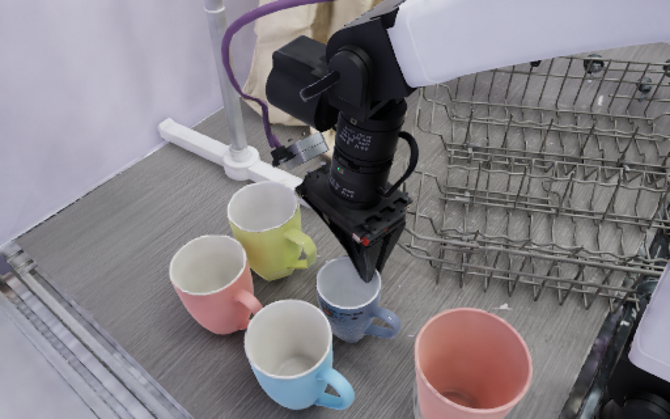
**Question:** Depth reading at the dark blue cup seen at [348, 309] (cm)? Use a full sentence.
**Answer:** Measured from the camera, the dark blue cup seen at [348, 309] is 48.5 cm away.

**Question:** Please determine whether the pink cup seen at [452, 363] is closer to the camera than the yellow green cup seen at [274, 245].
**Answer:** Yes.

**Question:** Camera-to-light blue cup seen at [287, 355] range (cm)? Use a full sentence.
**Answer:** From where the picture was taken, the light blue cup seen at [287, 355] is about 53.5 cm away.

